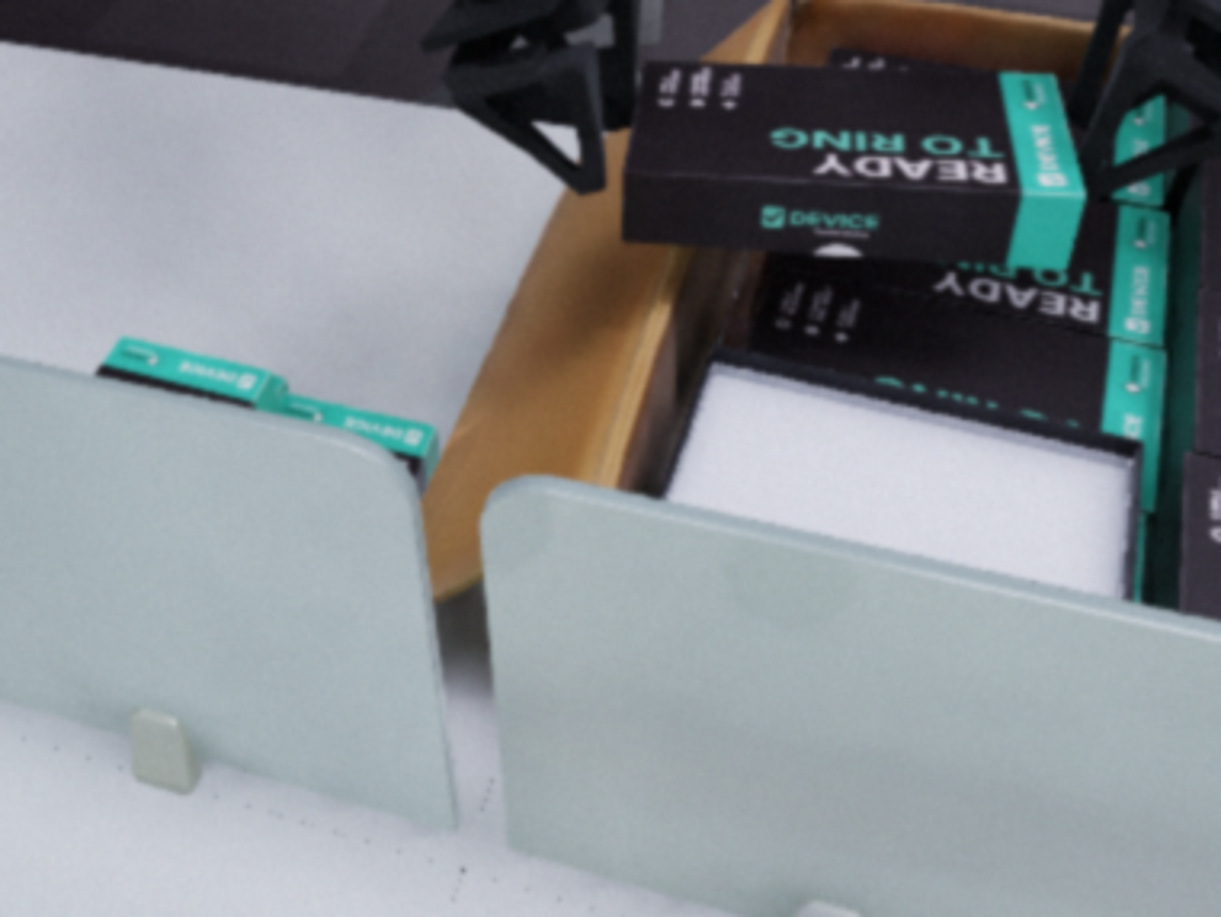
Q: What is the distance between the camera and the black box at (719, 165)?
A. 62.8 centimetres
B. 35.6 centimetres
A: A
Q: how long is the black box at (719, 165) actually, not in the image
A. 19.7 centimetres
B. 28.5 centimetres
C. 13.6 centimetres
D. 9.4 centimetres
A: A
